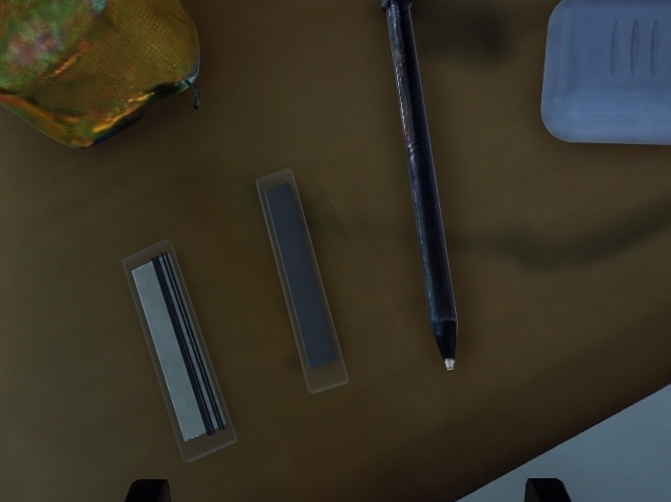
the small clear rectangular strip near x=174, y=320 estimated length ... 6.7 centimetres
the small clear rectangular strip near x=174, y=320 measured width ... 1.7 centimetres
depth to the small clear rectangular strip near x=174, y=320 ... 24.2 centimetres
